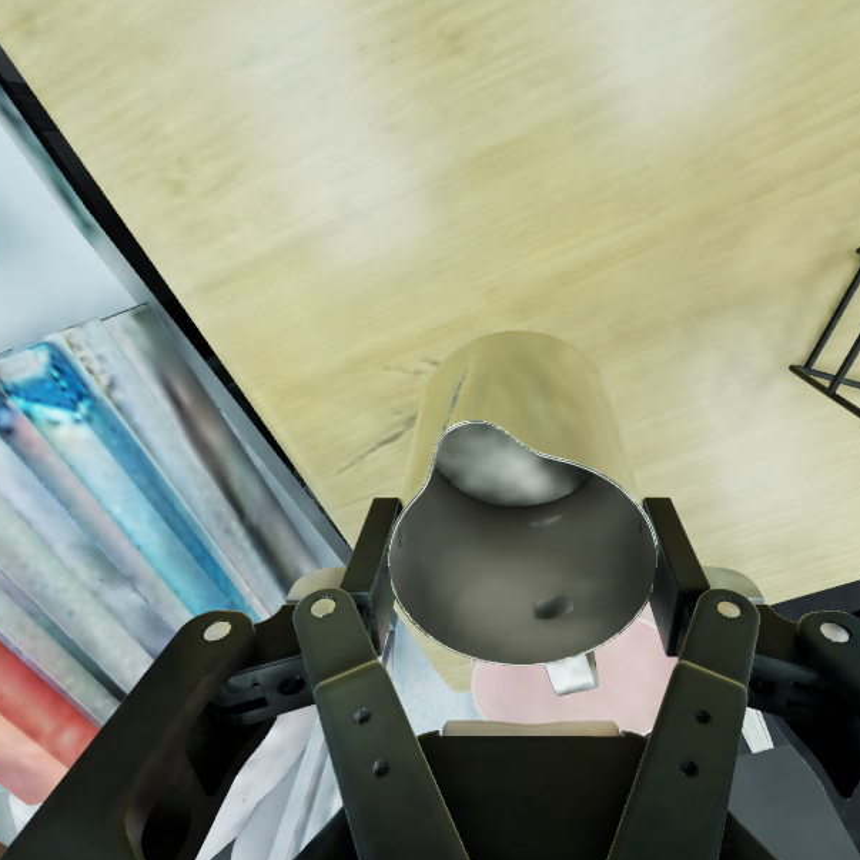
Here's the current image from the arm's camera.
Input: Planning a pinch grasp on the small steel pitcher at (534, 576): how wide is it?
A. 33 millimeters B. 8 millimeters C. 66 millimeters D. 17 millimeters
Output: C. 66 millimeters
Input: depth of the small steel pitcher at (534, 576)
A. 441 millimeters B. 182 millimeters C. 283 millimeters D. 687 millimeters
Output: B. 182 millimeters
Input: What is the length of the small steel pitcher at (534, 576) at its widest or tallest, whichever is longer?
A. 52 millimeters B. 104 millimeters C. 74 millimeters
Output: B. 104 millimeters
